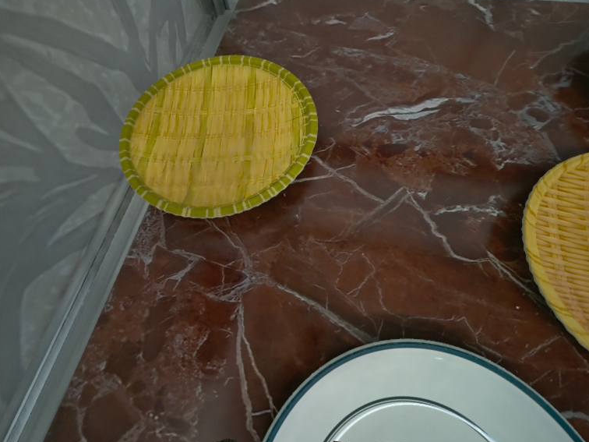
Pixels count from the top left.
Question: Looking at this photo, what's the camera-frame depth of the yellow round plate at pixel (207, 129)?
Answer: The estimated depth of the yellow round plate at pixel (207, 129) from the camera is 10.5 inches.

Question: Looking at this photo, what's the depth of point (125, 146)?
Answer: The estimated depth of point (125, 146) from the camera is 9.7 inches.

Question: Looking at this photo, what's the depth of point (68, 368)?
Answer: The estimated depth of point (68, 368) from the camera is 9.6 inches.

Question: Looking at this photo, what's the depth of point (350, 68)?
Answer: The estimated depth of point (350, 68) from the camera is 11.8 inches.

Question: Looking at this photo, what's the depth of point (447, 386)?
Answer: The estimated depth of point (447, 386) from the camera is 6.9 inches.

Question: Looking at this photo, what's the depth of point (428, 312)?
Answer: The estimated depth of point (428, 312) from the camera is 8.0 inches.

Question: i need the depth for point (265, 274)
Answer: The distance from the camera to point (265, 274) is 8.7 inches.

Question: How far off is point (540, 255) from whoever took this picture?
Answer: In this image, the depth of point (540, 255) is roughly 7.6 inches.

